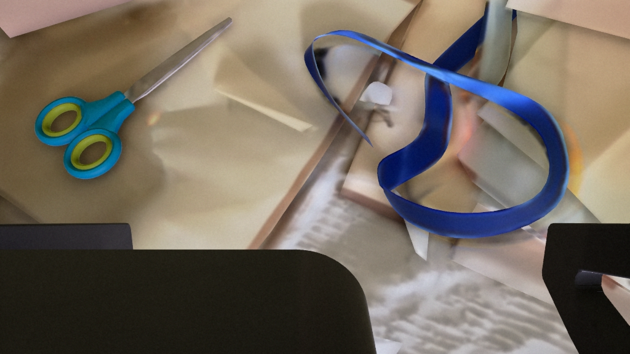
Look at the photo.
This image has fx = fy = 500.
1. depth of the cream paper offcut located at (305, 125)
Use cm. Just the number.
33.0
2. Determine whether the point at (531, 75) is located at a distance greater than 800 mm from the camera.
No
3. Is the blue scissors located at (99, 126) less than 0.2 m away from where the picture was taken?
No
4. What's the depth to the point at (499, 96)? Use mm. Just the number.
324
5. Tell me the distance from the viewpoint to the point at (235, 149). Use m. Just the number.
0.329
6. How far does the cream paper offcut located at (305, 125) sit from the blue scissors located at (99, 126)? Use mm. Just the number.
136
